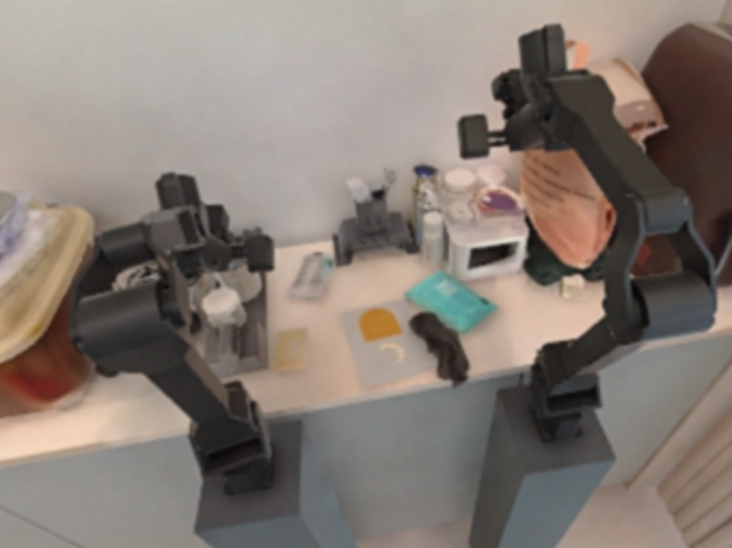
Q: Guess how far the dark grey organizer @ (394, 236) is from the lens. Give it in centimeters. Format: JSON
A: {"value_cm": 94.5}
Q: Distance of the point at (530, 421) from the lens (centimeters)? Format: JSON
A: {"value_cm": 68.5}
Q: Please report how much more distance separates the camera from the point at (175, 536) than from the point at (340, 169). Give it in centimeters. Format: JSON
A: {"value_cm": 17.9}
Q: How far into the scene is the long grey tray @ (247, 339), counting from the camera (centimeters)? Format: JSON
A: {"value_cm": 81.1}
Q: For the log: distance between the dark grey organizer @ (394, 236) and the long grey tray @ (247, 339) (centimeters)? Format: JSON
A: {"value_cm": 35.1}
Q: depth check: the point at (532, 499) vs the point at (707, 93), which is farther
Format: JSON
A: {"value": "point at (532, 499)"}
